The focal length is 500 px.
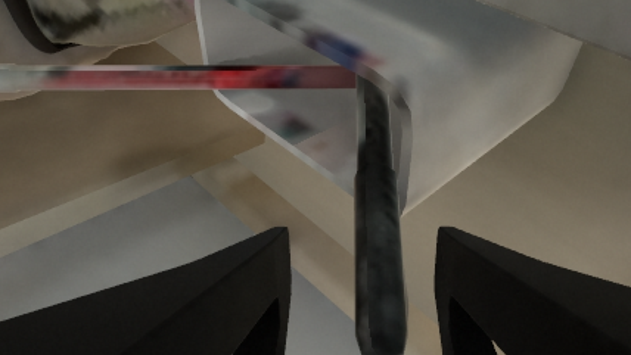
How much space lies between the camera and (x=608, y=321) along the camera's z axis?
3.7 cm

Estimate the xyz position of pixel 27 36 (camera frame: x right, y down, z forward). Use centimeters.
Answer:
(-13.3, -6.6, 24.2)

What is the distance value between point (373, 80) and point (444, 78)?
0.017 metres

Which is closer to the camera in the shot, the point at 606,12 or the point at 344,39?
the point at 606,12

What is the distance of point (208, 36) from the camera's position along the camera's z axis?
0.155 metres

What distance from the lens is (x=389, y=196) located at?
112mm

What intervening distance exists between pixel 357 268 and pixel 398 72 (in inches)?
1.65

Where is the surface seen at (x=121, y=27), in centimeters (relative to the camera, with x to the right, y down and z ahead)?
(-10.9, -8.6, 29.1)

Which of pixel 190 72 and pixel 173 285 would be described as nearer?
pixel 173 285

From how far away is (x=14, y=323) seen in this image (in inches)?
1.62

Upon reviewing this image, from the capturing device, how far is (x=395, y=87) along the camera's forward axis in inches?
3.95

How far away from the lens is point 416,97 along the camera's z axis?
0.337 feet

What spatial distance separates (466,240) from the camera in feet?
0.246

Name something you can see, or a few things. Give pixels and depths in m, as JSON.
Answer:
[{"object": "red writing utensil", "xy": [11, 75], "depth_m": 0.161}, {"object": "black pen", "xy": [382, 193], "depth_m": 0.112}]

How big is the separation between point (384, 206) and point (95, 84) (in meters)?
0.105

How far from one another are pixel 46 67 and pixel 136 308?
0.143 meters

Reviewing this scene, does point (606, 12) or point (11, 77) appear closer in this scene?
point (606, 12)

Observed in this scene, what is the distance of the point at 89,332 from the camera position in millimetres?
39
